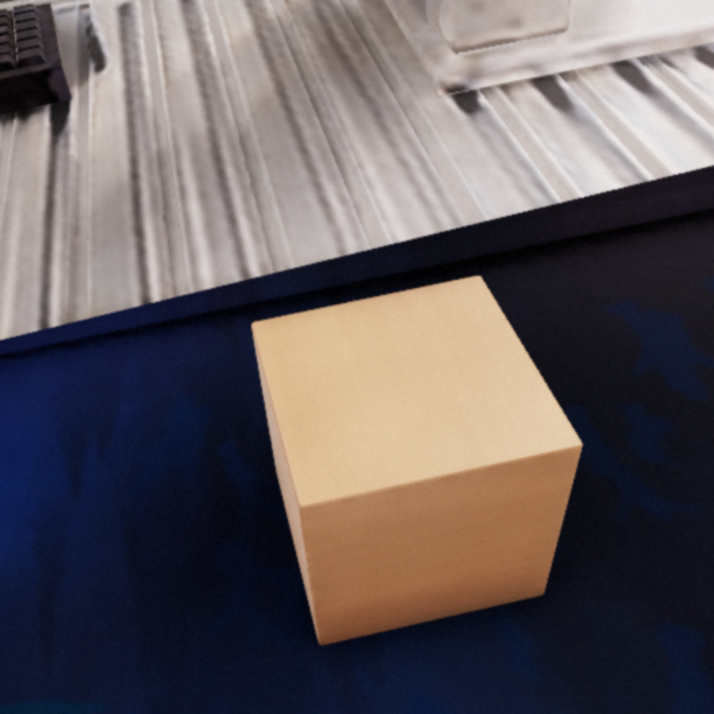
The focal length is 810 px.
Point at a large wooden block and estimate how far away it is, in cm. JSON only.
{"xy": [421, 464], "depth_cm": 16.5}
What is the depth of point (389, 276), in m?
0.301
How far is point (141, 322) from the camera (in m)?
0.291
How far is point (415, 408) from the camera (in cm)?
17.6
